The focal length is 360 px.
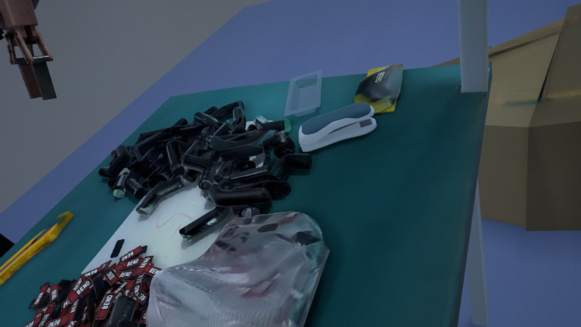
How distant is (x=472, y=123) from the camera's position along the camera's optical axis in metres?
0.486

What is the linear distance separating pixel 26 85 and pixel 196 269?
0.511 meters

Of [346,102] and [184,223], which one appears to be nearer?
[184,223]

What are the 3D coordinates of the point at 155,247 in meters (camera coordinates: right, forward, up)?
(-0.199, 0.536, -0.123)

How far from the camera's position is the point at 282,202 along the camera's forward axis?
1.673 ft

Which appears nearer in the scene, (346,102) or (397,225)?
(397,225)

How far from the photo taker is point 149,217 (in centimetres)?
59.8

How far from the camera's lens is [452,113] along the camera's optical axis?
51.6cm

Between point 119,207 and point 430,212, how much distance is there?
533 millimetres

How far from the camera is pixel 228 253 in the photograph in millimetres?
422

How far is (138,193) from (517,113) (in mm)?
945

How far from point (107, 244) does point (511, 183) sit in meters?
1.056

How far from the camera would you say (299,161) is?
20.93 inches

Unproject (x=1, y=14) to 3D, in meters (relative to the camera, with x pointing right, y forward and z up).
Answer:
(-0.453, 0.572, 0.233)

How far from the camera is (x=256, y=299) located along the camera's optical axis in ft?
1.169

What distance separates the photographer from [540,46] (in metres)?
1.125

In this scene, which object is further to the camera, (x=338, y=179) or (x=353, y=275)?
(x=338, y=179)
